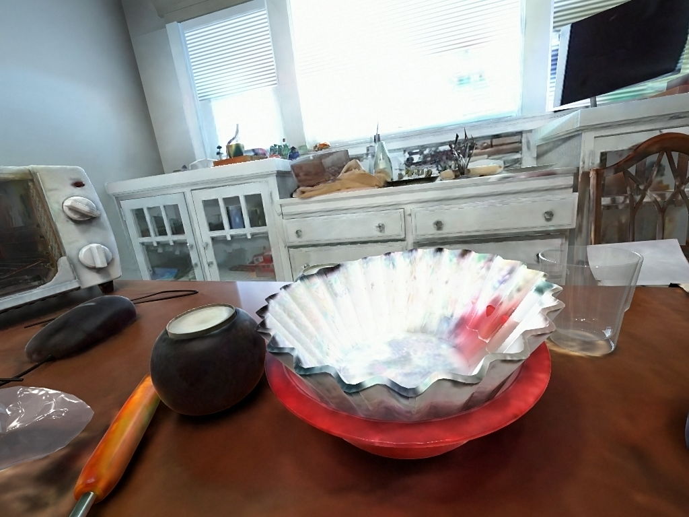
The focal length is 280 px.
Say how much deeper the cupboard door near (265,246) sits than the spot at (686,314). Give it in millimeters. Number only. 1420
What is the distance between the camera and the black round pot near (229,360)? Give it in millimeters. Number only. 164
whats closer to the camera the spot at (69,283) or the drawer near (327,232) spot at (69,283)
